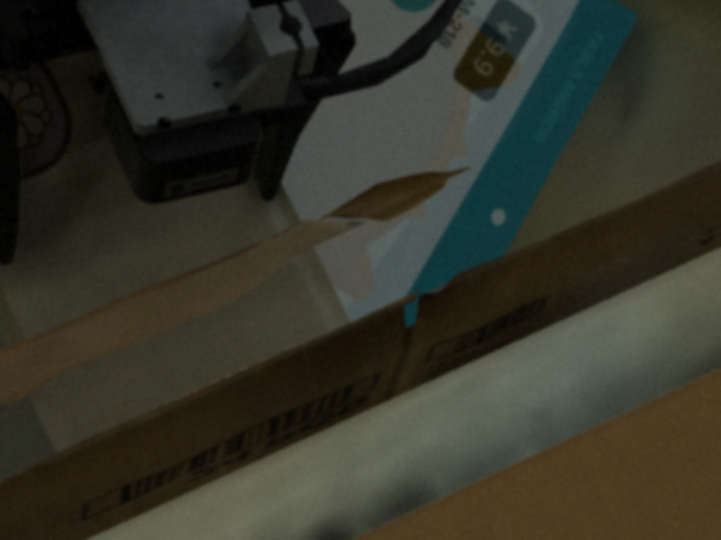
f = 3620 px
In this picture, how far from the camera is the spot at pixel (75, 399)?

1.27m

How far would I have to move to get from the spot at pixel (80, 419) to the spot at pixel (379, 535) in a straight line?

0.52m

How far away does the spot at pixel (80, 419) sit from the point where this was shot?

1.27m

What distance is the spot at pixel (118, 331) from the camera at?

1.01m

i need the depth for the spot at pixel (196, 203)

1.29m

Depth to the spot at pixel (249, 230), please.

1.29m

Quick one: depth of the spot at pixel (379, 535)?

0.76m

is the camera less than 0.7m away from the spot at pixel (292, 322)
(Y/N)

N

